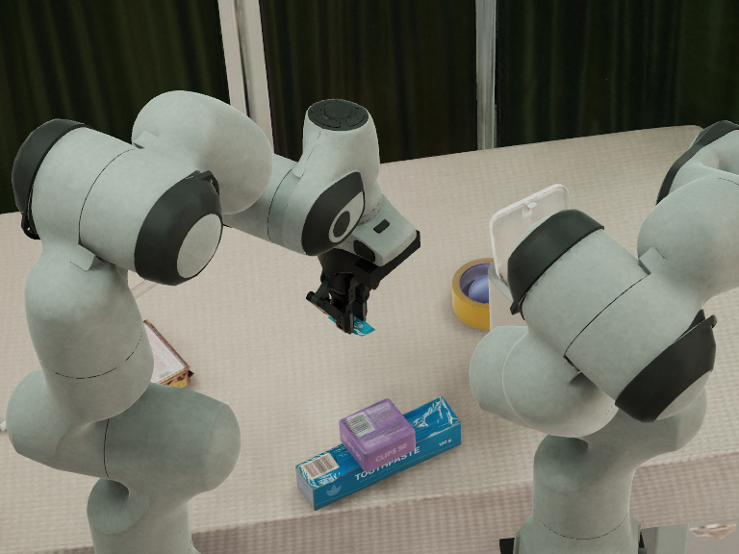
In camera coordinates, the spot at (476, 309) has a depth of 282 centimetres.
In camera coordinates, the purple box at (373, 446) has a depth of 260 centimetres.
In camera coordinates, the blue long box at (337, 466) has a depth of 263 centimetres.
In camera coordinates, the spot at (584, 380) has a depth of 201 centimetres.
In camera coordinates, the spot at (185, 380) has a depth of 278 centimetres.
